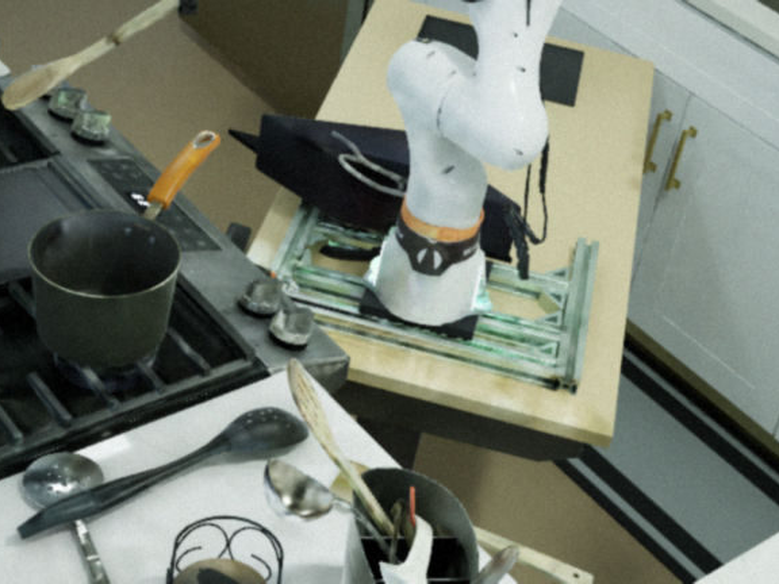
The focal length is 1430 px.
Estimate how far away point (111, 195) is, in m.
1.958
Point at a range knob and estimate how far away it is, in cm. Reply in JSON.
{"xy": [258, 299], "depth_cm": 180.4}
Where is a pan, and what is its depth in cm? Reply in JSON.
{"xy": [129, 296], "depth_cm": 157.1}
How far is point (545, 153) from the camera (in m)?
1.977
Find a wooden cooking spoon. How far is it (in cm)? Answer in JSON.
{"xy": [39, 75], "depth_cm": 169.2}
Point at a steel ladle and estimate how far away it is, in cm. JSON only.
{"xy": [296, 488], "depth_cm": 131.1}
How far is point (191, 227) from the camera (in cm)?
195.9
